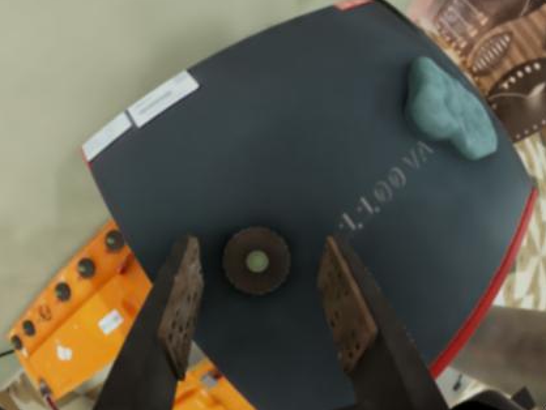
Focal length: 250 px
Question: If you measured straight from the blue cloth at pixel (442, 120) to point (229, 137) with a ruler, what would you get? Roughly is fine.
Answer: Looks like 14 centimeters.

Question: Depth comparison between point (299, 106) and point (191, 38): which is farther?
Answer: Point (191, 38) is more distant.

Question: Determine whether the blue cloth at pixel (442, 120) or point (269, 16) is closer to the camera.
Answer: Should be the blue cloth at pixel (442, 120).

